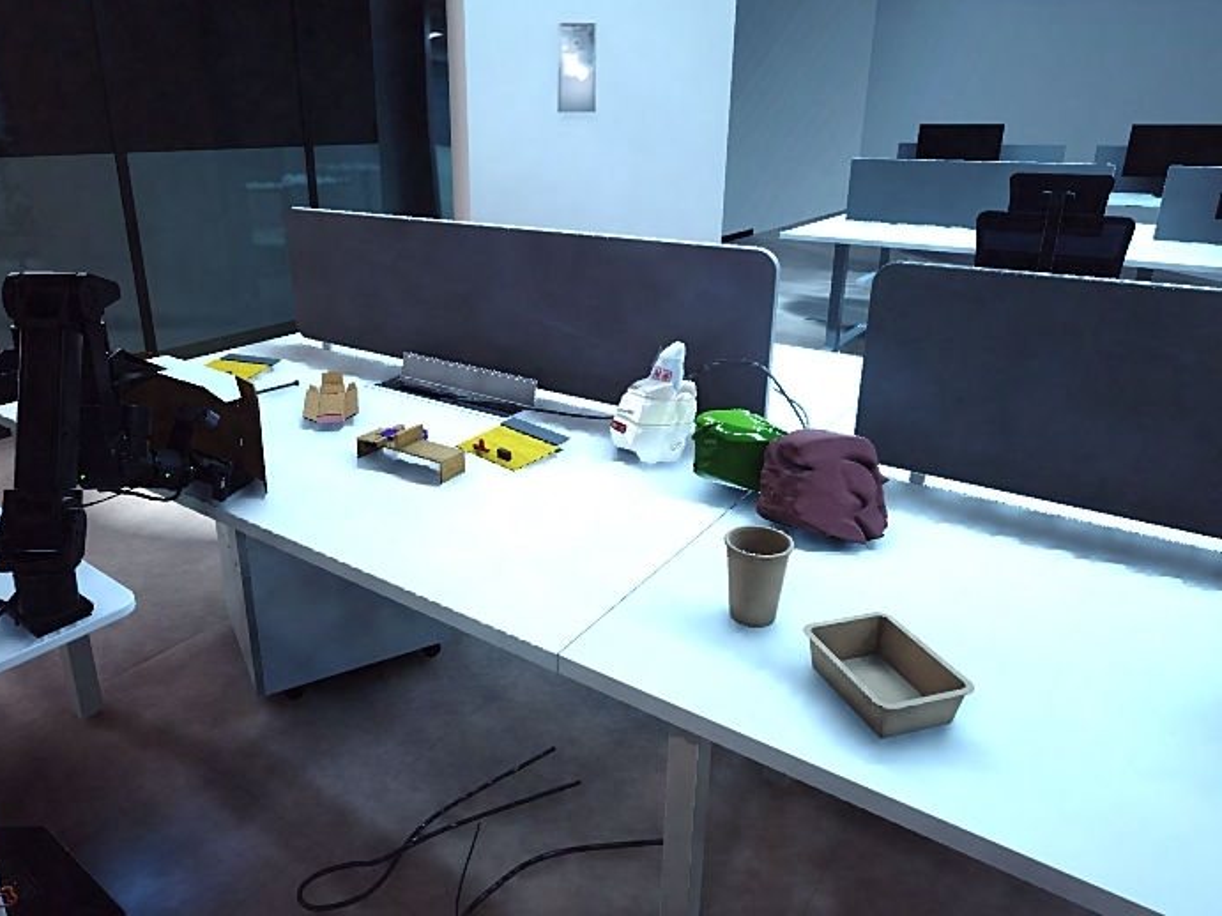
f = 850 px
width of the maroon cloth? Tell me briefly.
About 0.5 feet.
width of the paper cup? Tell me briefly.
About 0.2 feet.
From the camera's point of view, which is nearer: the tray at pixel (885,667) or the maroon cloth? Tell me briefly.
The tray.
